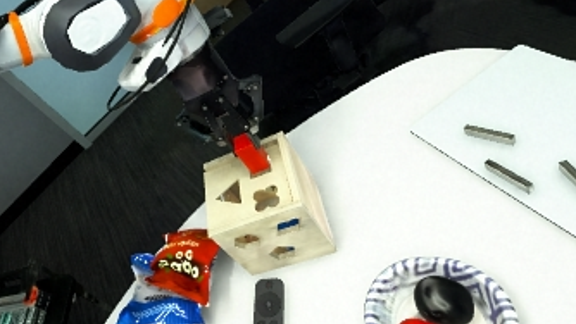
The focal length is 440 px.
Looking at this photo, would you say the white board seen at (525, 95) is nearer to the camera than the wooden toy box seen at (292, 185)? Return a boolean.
false
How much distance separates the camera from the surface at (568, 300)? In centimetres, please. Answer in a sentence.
The camera is 60.4 cm from the surface at (568, 300).
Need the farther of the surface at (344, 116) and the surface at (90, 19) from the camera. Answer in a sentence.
The surface at (344, 116) lies farther out.
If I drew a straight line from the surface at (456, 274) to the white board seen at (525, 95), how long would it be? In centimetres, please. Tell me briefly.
About 29.7 cm apart.
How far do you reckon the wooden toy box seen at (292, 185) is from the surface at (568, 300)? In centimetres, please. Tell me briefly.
Around 30.9 cm, point to point.
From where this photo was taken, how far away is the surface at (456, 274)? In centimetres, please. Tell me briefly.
Approximately 62.5 cm.
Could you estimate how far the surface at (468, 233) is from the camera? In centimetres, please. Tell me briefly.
About 67.8 cm.
